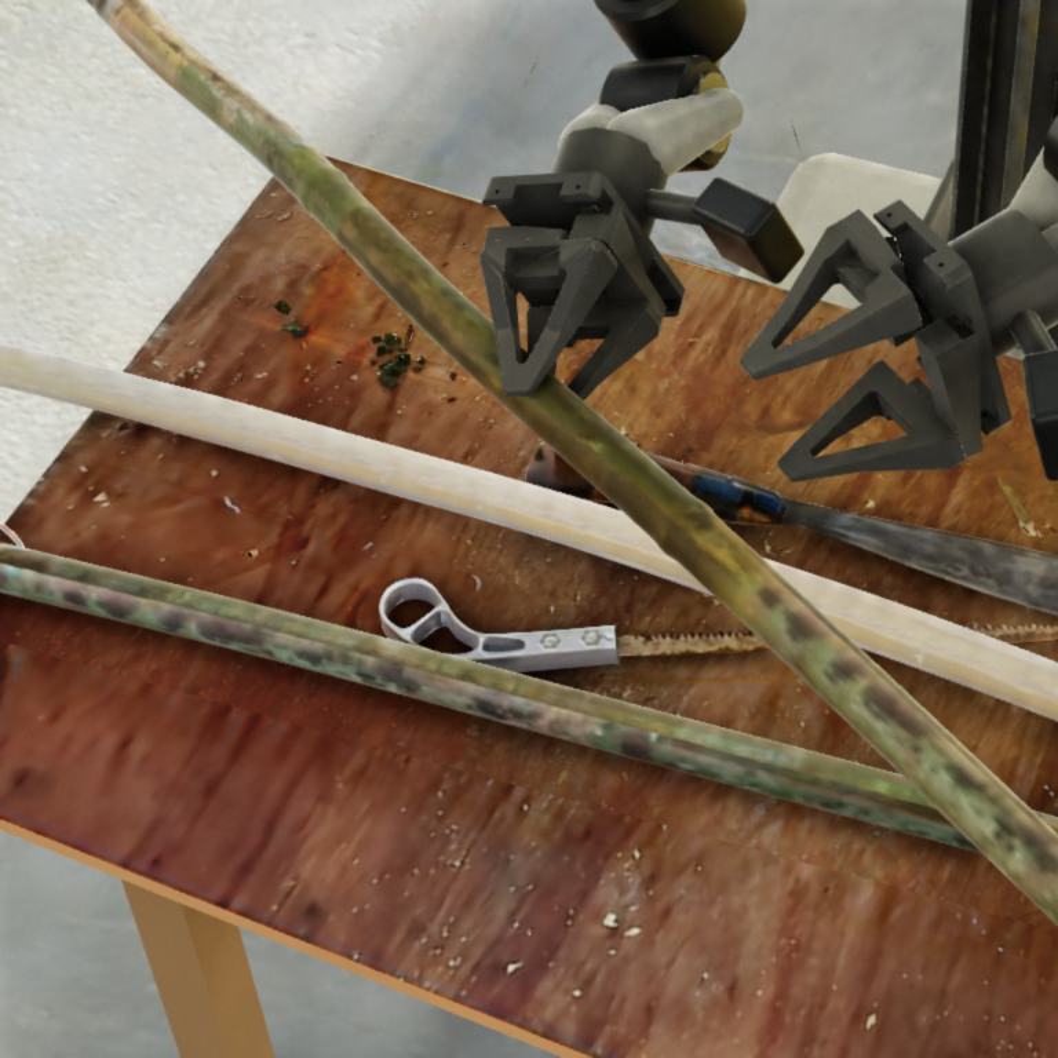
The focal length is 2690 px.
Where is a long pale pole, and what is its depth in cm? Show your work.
Location: (604, 529)
Edges: (352, 483), (365, 438)
Apparent size = sqrt((365 - 352)^2 + (483 - 438)^2) = 47 px
True size: about 2.6 cm
Depth = focal length * true size / apparent size = 2690 * 2.6 / 47 = 148.8 cm
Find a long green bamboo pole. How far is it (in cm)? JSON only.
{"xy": [385, 659], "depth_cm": 138.3}
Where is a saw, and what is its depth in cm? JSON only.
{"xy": [486, 649], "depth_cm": 141.2}
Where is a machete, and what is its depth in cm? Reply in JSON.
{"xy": [754, 503], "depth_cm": 144.5}
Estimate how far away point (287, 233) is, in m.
1.630
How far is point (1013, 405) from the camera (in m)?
1.503
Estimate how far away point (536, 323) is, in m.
1.323
